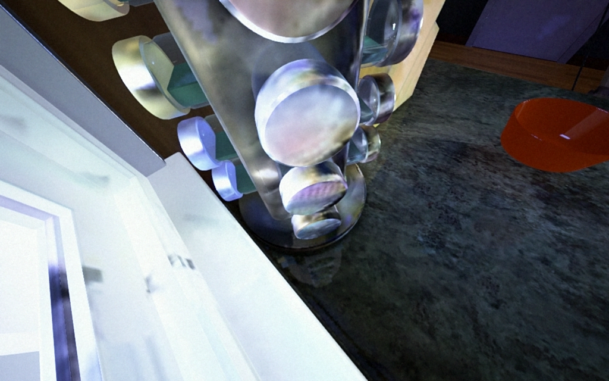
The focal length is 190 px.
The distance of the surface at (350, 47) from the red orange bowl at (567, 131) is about 41.4 centimeters.
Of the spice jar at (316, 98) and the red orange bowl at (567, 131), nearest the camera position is the spice jar.
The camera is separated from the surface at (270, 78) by 7.2 centimeters.
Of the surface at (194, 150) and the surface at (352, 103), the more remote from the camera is the surface at (194, 150).
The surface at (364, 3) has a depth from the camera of 8.7 centimeters.
